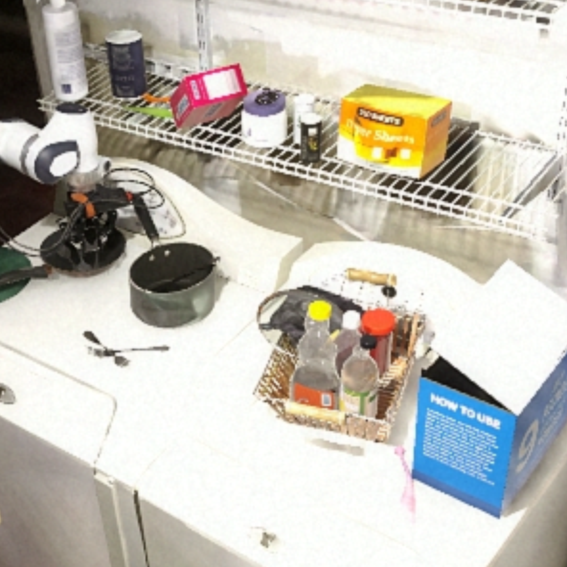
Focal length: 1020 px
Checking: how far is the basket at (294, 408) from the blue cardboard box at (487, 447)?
0.32 m

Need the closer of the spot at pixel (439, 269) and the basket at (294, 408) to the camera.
The basket at (294, 408)

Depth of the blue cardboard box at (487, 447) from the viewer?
1.64 m

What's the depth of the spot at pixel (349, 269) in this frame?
2.09 m

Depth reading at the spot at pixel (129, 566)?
2.06 m

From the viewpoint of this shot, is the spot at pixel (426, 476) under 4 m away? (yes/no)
Yes

